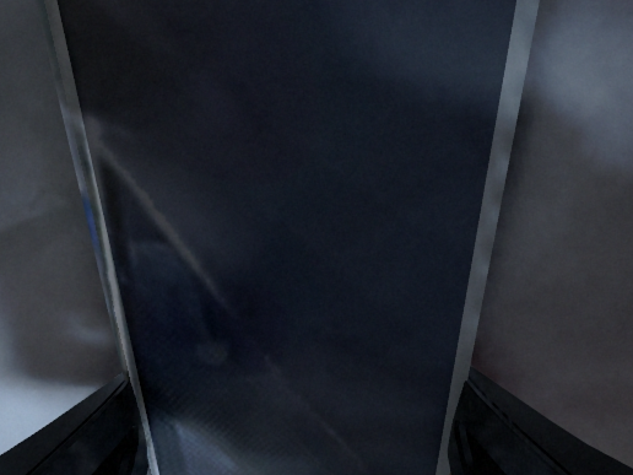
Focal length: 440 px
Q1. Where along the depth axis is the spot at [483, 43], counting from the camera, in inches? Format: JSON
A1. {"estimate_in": 2.5}

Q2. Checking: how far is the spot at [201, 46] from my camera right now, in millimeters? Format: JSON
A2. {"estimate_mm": 65}

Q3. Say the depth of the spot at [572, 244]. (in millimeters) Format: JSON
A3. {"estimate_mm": 81}

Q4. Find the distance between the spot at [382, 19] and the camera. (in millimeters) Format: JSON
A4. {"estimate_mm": 63}

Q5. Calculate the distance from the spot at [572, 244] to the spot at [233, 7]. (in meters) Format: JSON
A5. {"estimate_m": 0.071}

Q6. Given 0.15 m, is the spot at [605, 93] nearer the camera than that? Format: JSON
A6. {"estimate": true}

